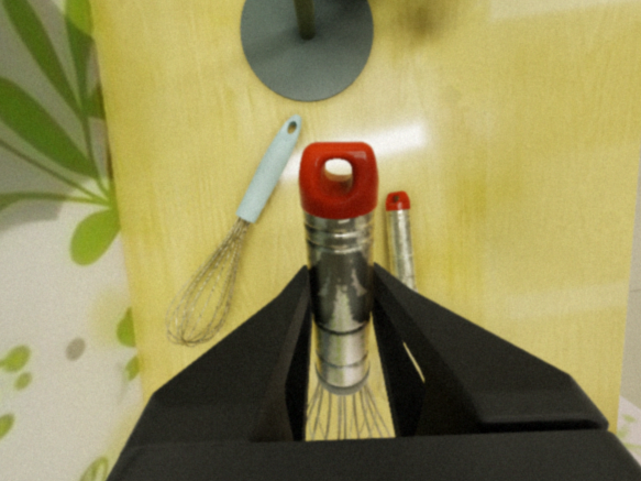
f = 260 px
The side of the gripper that the whisk @ [256, 198] is on is the left.
The side of the gripper that the dark grey hook rack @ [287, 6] is on is the left.
According to the wrist camera, the dark grey hook rack sits relative to the claw's center line at 14 cm up.
Moving straight along its axis, the tool tip reaches the level of the dark grey hook rack after 26 cm.
